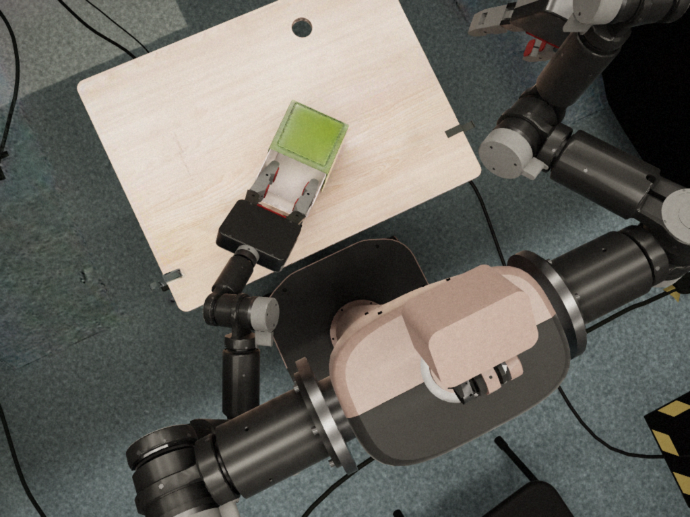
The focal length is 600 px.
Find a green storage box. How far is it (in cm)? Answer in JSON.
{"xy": [323, 146], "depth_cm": 131.0}
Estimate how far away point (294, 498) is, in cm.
195.8
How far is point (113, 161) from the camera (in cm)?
139.4
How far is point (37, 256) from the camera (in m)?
1.954
